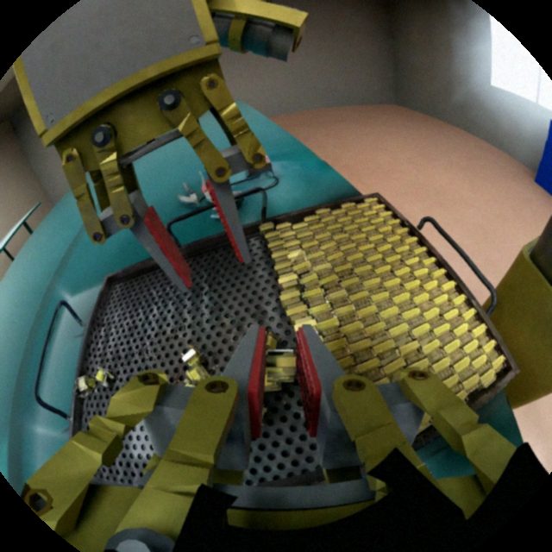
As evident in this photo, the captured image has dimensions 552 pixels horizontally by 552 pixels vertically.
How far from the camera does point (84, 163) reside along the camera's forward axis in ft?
0.250

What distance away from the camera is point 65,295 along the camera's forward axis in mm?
305

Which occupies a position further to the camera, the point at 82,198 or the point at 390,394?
the point at 82,198

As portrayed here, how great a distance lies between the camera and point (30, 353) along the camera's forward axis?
0.230m

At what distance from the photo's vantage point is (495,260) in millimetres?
984

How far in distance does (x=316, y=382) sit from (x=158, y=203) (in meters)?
0.490

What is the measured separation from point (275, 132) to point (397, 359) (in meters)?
0.686

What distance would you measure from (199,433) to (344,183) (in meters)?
0.376

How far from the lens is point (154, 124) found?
3.19 inches

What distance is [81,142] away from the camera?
0.069m

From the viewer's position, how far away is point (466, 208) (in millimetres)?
1323

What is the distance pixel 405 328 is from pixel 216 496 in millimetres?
182

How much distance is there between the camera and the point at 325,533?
0.8 cm

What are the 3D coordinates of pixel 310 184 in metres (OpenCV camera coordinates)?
(0.057, -0.149, 0.356)

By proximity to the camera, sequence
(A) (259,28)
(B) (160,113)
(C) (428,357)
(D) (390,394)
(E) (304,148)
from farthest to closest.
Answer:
(E) (304,148)
(A) (259,28)
(C) (428,357)
(B) (160,113)
(D) (390,394)

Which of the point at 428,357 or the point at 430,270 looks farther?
the point at 430,270

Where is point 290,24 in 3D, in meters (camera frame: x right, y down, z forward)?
(0.017, -0.293, 0.157)
